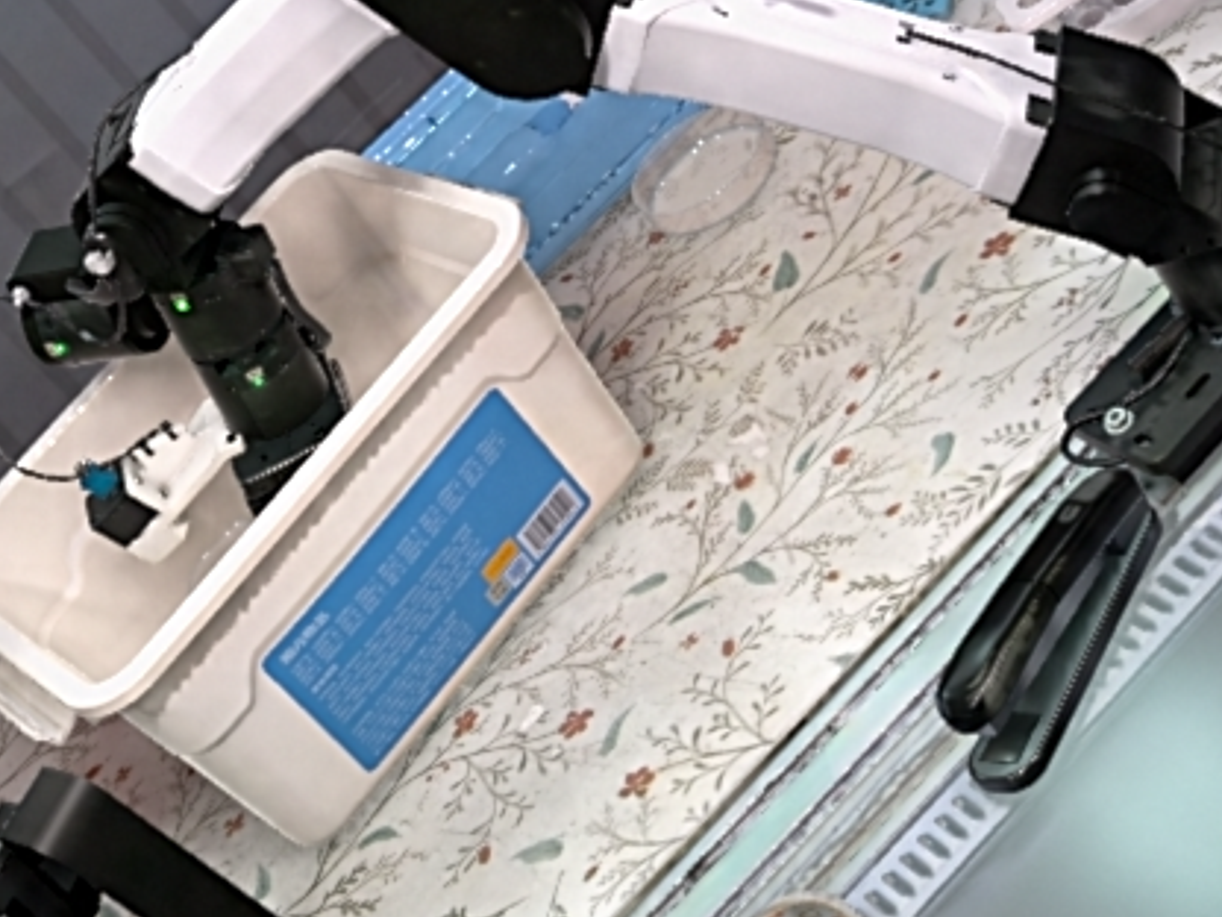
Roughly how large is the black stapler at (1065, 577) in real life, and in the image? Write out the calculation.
Physical span ~ 15.0 cm
Edge pixels: (969, 772), (1121, 467)
Apparent span = sqrt((1121 - 969)**2 + (772 - 467)**2) = 341 px
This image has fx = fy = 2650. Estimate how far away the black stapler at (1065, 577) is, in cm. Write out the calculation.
Distance = focal length * physical span / apparent span = 2650 * 15.0 / 341 = 116.6 cm
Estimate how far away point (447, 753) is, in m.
1.345
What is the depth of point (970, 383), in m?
1.319
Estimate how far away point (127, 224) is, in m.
1.265
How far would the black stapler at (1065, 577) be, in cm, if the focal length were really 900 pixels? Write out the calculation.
Distance = focal length * physical span / apparent span = 900 * 15.0 / 341 = 39.6 cm
